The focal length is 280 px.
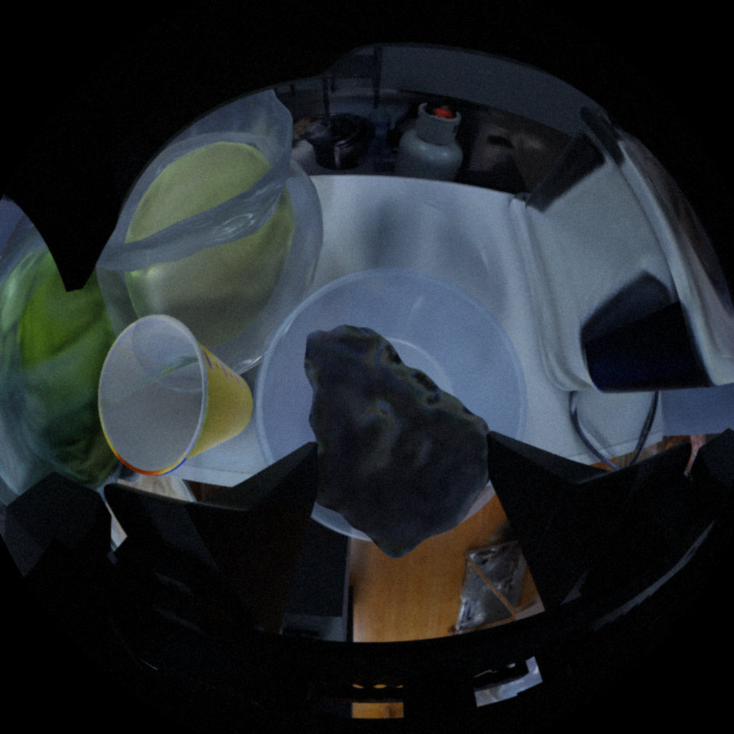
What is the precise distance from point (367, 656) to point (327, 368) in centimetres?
9.8

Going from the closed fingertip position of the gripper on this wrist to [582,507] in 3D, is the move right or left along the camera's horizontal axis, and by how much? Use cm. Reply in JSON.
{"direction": "right", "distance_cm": 3.7}

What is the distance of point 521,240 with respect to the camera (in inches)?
9.88

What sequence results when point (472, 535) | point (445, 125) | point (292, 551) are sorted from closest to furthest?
point (292, 551), point (445, 125), point (472, 535)

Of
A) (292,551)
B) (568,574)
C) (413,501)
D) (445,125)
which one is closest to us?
(568,574)

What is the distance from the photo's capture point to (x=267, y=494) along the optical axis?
0.205 ft

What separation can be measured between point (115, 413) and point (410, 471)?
176 mm

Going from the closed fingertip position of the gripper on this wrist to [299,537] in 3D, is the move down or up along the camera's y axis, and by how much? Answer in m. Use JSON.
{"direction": "down", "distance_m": 0.022}

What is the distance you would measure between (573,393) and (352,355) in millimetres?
242

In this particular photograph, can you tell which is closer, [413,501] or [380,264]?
[413,501]

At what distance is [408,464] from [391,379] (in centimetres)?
3.4

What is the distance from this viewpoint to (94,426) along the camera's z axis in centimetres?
11.8

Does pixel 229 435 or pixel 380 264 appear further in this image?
pixel 380 264

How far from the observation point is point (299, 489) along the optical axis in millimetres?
82

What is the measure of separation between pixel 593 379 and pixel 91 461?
0.389m

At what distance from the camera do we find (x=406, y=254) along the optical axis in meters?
0.248

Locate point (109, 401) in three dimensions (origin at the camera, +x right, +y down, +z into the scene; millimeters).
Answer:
(-160, 21, 119)

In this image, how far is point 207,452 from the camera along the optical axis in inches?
8.25

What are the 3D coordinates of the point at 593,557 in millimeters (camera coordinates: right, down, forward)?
(53, 44, 38)

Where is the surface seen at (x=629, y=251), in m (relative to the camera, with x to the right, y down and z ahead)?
(0.179, -0.079, 0.117)

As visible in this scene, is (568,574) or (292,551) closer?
(568,574)

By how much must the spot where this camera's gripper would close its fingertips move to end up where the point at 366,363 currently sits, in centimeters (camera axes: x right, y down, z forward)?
(-1.5, -3.5, 0.3)

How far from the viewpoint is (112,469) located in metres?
0.149

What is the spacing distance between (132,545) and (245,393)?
16.5 cm

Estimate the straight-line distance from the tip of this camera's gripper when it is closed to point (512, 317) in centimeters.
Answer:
20.1

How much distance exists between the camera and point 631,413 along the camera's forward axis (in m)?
0.228

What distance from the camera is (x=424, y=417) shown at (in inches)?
4.15
